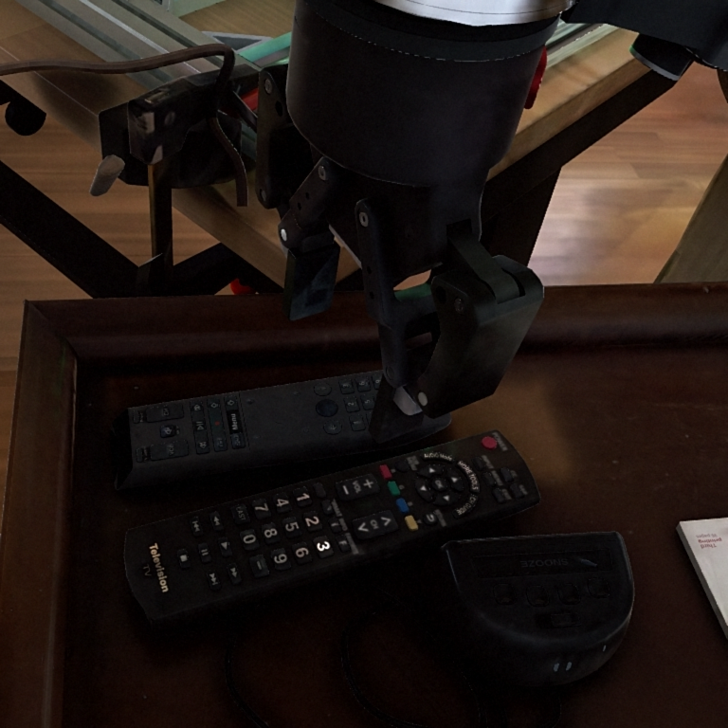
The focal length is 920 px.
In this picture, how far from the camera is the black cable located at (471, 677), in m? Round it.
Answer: 0.42 m
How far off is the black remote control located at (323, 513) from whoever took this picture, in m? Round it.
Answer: 0.46 m
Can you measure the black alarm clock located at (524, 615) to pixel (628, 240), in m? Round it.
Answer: 1.46 m
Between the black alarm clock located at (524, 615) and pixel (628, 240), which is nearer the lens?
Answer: the black alarm clock located at (524, 615)
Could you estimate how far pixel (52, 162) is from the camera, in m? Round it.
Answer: 1.71 m
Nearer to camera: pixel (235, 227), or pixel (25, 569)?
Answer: pixel (25, 569)
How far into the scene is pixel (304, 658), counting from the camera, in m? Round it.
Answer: 0.43 m
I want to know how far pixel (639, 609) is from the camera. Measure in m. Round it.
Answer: 0.47 m
